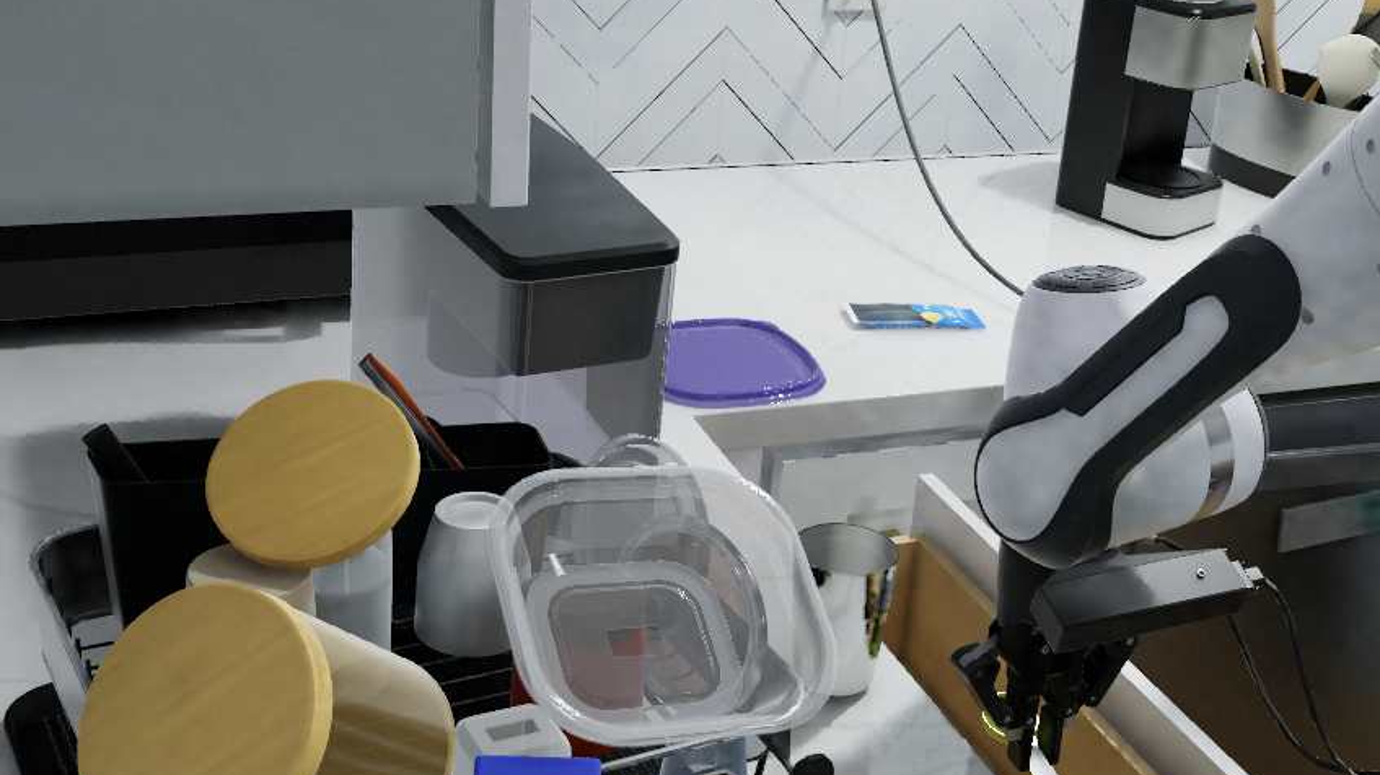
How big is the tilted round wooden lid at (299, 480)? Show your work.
Real span ≈ 10.9 cm
Endpoints: (215, 523), (410, 425)
Span in pixels = √((410 − 215)² + (523 − 425)²) = 218 px
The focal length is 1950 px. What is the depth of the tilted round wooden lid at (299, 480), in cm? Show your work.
Depth = focal length × real span ÷ span in pixels = 1950 × 10.9 ÷ 218 = 97.5 cm
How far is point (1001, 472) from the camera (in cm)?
108.4
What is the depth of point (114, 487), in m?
1.061
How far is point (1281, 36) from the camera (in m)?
2.514
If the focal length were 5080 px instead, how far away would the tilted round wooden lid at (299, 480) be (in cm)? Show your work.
Depth = focal length × real span ÷ span in pixels = 5080 × 10.9 ÷ 218 = 254.0 cm
